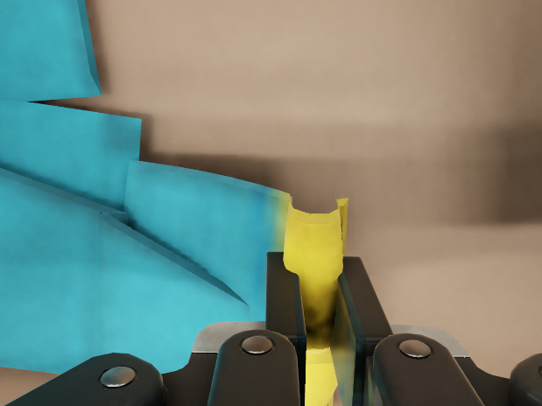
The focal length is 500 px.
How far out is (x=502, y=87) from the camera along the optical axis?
0.134 meters

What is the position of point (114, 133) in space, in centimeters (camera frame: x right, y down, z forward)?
(-4.2, -1.8, 13.2)

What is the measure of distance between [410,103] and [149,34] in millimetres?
72

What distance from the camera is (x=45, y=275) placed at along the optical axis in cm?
14.0

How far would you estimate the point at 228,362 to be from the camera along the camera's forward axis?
0.070 meters

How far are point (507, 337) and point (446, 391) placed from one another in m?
0.108

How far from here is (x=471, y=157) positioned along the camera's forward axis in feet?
0.461

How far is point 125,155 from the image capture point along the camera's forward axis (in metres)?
0.134

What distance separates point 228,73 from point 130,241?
0.052 metres

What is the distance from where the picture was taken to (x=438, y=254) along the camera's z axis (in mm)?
150

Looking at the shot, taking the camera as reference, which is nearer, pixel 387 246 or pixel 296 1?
pixel 296 1

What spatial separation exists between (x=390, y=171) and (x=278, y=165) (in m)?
0.032

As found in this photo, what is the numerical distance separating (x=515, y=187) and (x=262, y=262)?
77 mm

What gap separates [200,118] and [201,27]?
2.4 cm

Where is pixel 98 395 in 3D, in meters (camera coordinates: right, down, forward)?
(-0.022, 0.025, 0.064)

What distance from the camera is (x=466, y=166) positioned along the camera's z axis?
0.141 metres

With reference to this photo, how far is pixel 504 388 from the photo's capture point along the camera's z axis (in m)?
0.075

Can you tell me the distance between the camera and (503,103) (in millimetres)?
136

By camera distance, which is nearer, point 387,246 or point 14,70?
point 14,70

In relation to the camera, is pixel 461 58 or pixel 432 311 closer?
pixel 461 58

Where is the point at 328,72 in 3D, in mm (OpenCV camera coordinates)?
(15, -35, 133)
